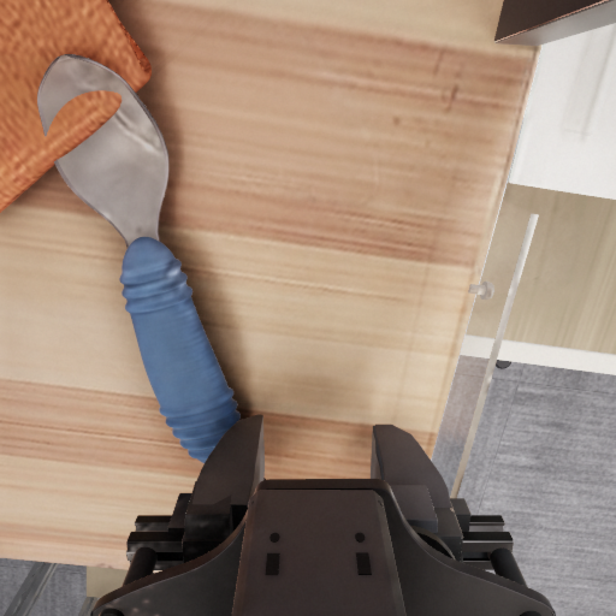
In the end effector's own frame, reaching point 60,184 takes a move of 7.5 cm to the left, 8.6 cm up and 0.6 cm forward.
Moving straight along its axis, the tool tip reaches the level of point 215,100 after 0.7 cm.
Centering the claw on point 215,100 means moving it 2.8 cm to the left and 10.9 cm up.
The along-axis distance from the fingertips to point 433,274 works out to 0.7 cm.
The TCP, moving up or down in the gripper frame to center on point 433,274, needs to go 5.8 cm up.
